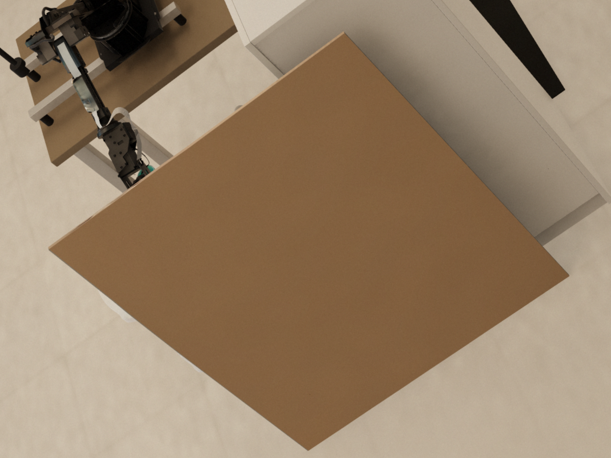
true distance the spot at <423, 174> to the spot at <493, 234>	0.23 m.
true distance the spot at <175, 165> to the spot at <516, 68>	0.77 m.
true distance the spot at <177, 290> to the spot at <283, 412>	0.43 m.
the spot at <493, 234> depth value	3.16 m.
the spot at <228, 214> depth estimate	2.95 m.
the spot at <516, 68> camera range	3.25 m.
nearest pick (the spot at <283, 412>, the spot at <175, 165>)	The spot at <175, 165>.
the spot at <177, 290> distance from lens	3.04 m.
